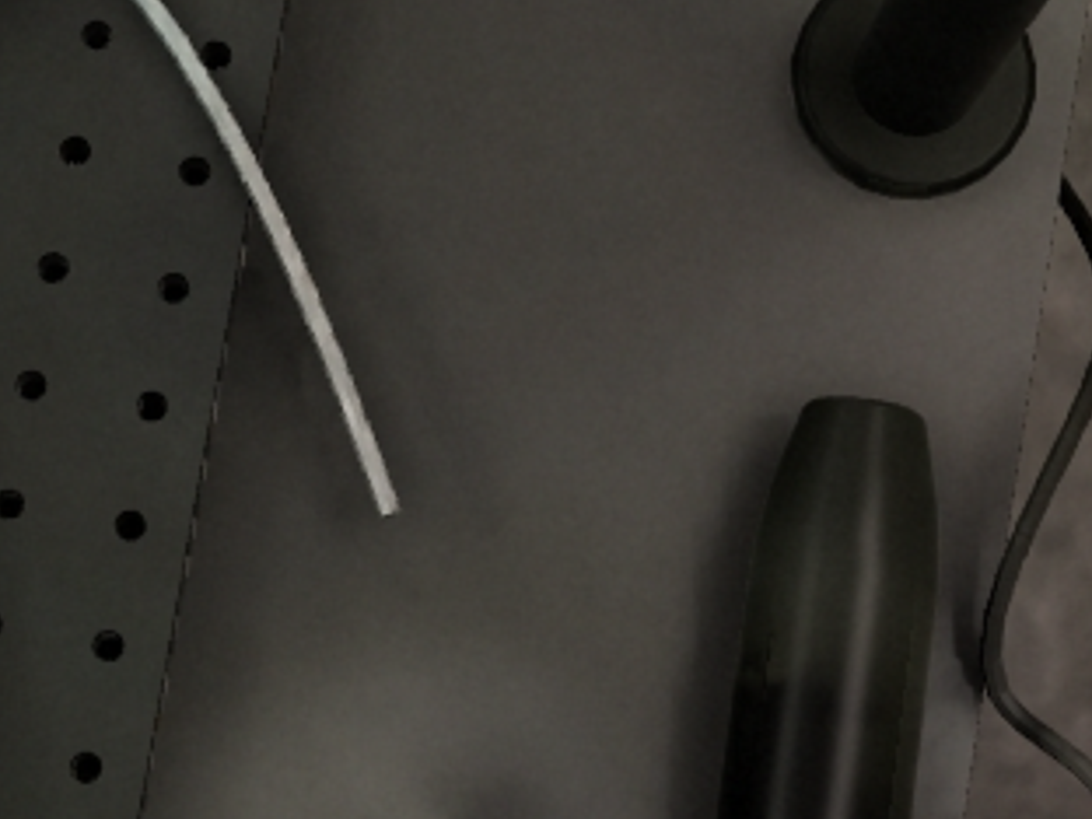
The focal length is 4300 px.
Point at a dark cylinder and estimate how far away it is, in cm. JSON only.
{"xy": [824, 708], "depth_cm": 85.4}
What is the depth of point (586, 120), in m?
0.916
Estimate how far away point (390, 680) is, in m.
0.895
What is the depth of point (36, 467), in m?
0.888
